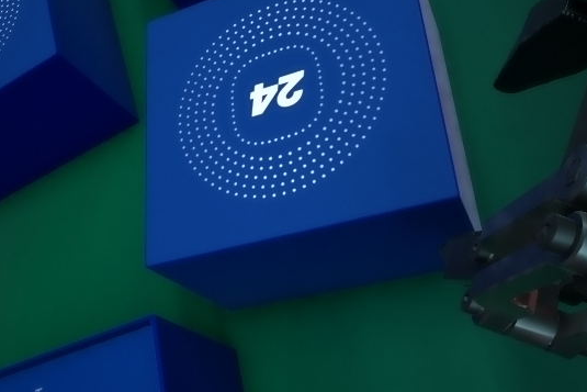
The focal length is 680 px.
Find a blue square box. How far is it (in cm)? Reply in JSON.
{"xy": [367, 176], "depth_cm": 24.6}
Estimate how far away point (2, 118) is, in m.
0.375
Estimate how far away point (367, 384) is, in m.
0.295
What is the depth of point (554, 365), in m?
0.266
